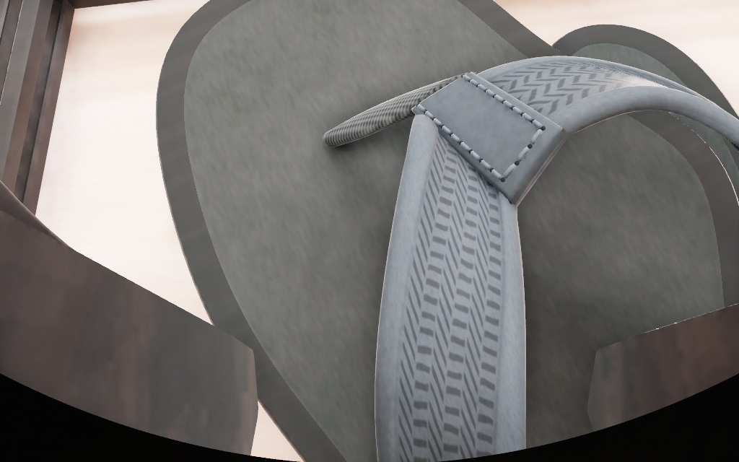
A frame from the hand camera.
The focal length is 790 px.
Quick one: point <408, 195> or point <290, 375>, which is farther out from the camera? point <290, 375>
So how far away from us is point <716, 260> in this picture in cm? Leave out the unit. 17.1
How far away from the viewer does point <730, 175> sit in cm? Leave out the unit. 20.1
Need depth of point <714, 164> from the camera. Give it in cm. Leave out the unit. 17.8
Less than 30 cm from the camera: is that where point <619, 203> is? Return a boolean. True
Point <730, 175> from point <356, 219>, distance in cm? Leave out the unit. 9.8
